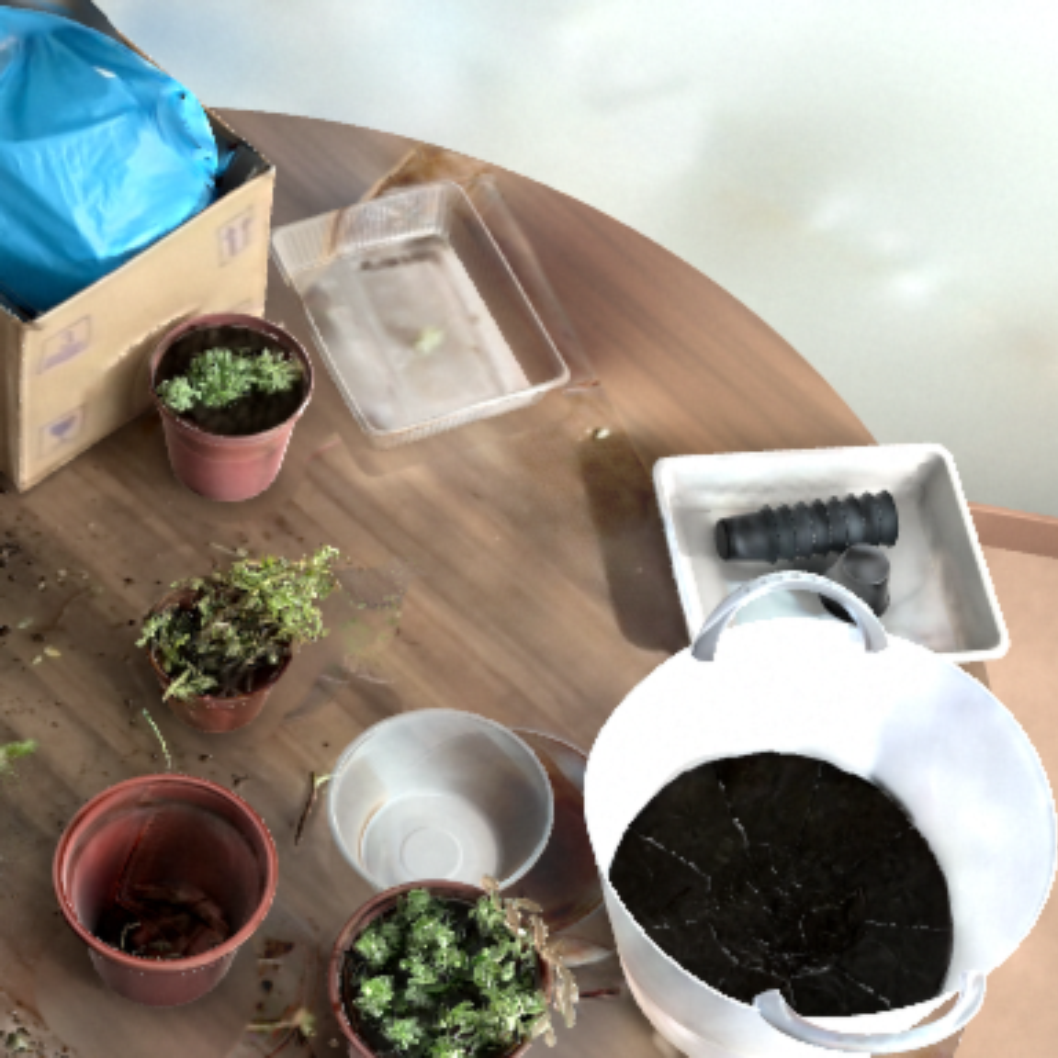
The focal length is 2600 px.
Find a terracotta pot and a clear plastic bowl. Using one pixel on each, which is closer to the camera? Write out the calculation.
Terracotta pot: pixel (398, 987), depth ≈ 175.8 cm
Clear plastic bowl: pixel (414, 803), depth ≈ 196.8 cm
Compare the depths: 175.8 < 196.8
Closer: terracotta pot
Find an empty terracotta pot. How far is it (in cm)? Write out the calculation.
Position in the image: (161, 847)
Edges: (107, 788), (228, 968)
Apparent span = √((228 - 107)² + (968 - 788)²) = 217 px
Actual span ≈ 15.1 cm
Depth = focal length × actual span / apparent span = 2600 × 15.1 / 217 = 180.9 cm
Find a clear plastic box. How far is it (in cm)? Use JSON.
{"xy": [450, 326], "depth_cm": 224.6}
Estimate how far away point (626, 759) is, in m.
1.85
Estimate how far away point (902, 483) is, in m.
2.23
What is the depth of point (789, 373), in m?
2.29
